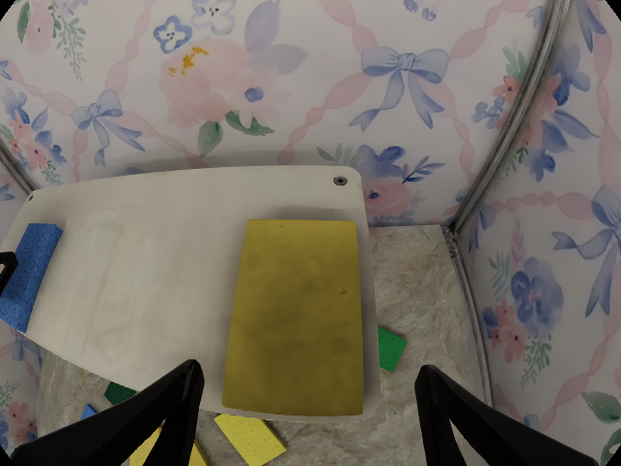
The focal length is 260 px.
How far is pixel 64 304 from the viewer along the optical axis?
5.79 inches

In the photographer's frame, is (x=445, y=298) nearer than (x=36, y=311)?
No

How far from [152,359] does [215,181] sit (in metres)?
0.155

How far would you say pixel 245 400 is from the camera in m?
0.104

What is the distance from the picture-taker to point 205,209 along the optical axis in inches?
7.83

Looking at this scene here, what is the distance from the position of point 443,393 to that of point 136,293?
0.640 feet

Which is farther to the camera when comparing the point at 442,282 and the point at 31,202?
the point at 442,282

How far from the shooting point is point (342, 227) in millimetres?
160

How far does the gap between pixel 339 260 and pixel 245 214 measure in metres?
0.088

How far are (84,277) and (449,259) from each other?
2.164 ft

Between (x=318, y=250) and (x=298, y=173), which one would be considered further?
(x=298, y=173)

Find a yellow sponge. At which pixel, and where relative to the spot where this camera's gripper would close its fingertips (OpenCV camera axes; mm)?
(279, 286), offset (-16, -29, 50)

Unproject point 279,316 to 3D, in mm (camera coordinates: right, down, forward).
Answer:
(-16, 43, 129)

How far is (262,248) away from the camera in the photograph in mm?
152

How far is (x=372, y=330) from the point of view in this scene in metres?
0.144

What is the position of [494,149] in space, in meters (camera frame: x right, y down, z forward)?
(0.381, -0.174, 0.423)

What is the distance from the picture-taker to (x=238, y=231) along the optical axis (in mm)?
186

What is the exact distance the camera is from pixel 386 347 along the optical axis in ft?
1.426
